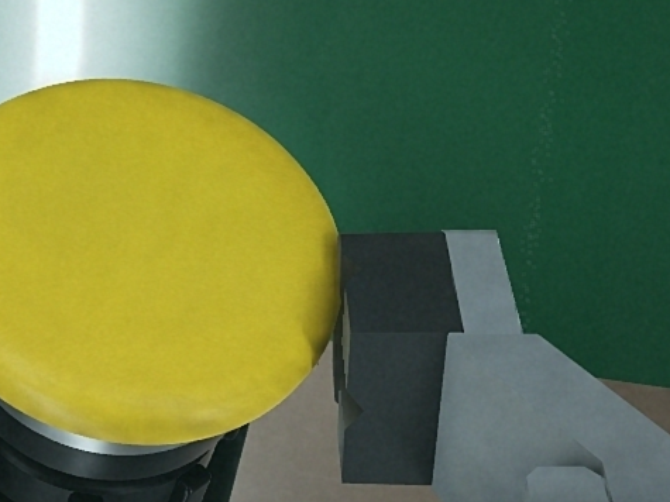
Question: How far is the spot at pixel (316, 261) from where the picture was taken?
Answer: 14.2cm.

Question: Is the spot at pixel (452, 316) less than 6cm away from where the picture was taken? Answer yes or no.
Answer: No.

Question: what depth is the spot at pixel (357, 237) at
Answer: 14.2cm.

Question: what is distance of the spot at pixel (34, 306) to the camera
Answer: 13.0cm.

